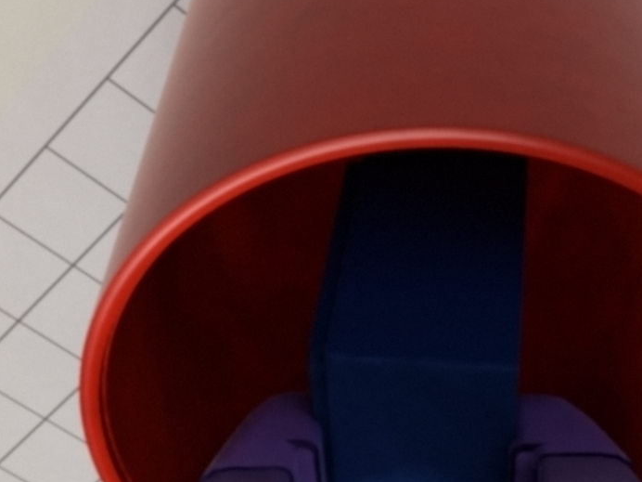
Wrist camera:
Along the optical axis, the spot at x=8, y=316 is offset behind the spot at x=538, y=242 by 2.1 inches.
From the look of it, the blue block at x=431, y=274 is 4.9 inches from the camera.
The distance from the camera to the spot at x=534, y=305 is 7.2 inches.
The actual distance between the blue block at x=431, y=274 and the spot at x=633, y=279 is close to 2.2 inches.
In camera coordinates, the spot at x=633, y=279 has a depth of 6.8 inches.
The scene depth at the spot at x=123, y=95 is 8.6 inches.
